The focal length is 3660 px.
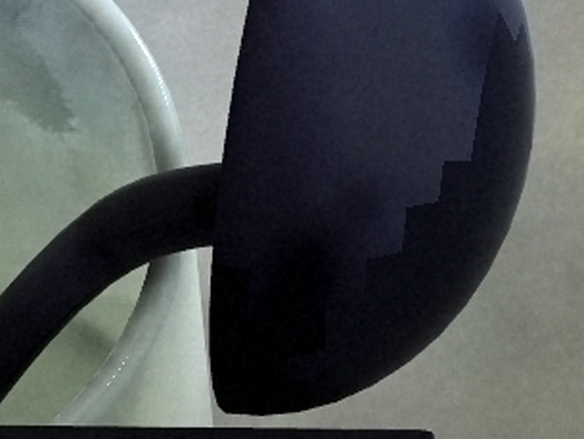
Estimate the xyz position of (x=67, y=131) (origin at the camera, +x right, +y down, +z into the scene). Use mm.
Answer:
(-44, -17, 712)

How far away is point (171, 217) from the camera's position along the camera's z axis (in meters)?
0.605

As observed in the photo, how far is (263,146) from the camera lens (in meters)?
0.498

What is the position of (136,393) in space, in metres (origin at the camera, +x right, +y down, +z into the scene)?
(-0.027, 0.030, 0.632)

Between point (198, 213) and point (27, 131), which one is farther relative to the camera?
point (27, 131)

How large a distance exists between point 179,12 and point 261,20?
1.161 ft

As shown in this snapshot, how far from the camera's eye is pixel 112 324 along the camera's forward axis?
0.799 m

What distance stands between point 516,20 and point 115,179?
0.650 ft

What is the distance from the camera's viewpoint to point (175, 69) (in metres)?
0.847

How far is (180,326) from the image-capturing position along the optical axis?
25.47 inches

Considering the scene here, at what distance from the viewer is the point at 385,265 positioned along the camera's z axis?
1.664 ft

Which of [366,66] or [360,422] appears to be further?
[360,422]

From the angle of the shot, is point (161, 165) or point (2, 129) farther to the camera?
point (2, 129)

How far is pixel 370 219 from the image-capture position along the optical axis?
0.503m

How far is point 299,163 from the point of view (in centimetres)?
49.8

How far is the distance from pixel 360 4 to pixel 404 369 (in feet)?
1.051

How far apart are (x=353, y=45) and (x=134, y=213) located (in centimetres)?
12.5
